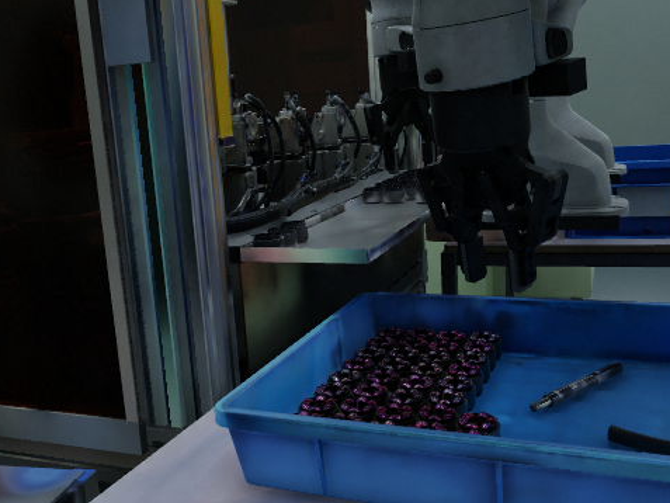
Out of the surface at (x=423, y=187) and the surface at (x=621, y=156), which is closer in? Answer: the surface at (x=423, y=187)
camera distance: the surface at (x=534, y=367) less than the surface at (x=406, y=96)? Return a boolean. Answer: true
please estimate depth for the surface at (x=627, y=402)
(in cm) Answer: approximately 70 cm
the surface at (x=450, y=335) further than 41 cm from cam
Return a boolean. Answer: true
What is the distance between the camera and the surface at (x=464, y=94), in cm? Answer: approximately 57 cm
